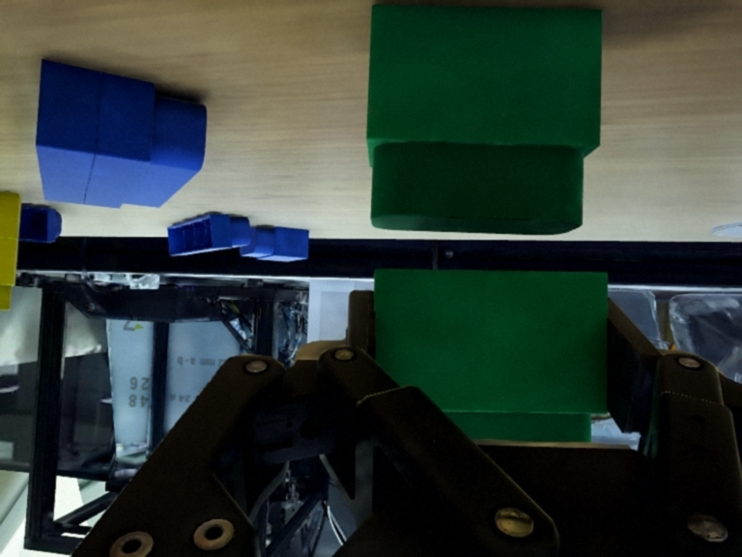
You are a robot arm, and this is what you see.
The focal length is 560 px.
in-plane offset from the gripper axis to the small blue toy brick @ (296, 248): Left by 12.2 cm / down by 11.3 cm.
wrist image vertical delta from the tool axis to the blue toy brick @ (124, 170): Up by 3.3 cm.
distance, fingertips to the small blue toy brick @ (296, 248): 44.3 cm.
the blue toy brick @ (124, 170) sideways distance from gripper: Left by 13.5 cm.
